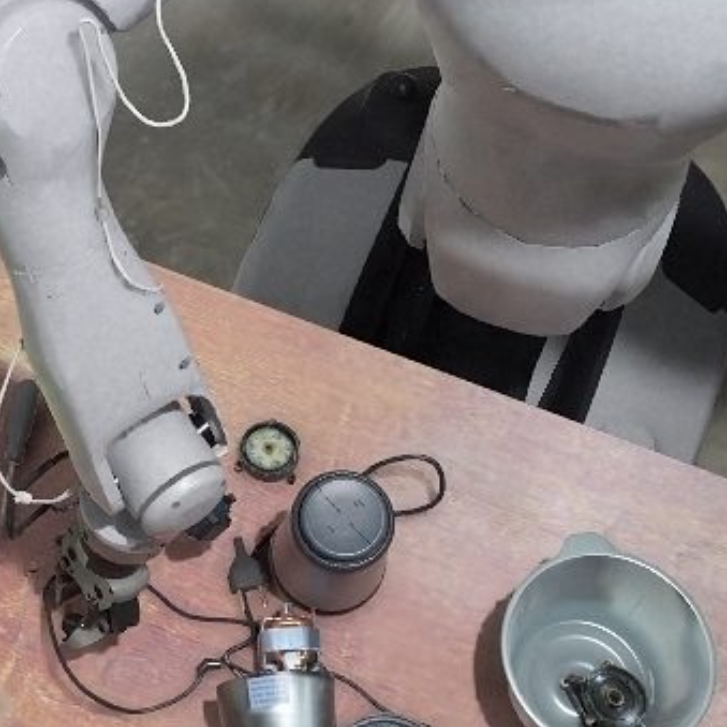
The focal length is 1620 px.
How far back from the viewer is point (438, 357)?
2022mm

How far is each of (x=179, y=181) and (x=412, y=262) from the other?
1.475 feet

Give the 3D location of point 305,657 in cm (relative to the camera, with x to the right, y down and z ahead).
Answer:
(-4.9, 24.7, 136.8)

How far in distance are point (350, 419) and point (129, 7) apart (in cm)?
58.0

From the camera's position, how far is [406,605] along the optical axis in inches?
56.68

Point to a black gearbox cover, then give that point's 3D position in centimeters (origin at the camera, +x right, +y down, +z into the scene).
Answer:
(633,715), at (23.0, 30.0, 139.9)

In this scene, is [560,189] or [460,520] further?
[460,520]

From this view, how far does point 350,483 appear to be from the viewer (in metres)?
1.320

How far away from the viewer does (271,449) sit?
4.858 ft

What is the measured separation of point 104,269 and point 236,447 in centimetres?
44.7

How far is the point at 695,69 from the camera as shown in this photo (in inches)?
41.06

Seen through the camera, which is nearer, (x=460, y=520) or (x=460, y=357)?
(x=460, y=520)

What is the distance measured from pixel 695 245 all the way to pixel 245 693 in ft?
3.369

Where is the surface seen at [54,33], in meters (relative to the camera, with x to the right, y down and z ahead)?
(-0.188, -0.201, 0.980)

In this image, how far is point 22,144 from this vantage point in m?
0.990

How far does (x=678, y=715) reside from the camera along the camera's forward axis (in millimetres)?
1364

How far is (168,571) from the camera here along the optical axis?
4.677 ft

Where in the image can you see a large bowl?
[659,638]

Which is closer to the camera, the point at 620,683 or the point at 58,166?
the point at 58,166
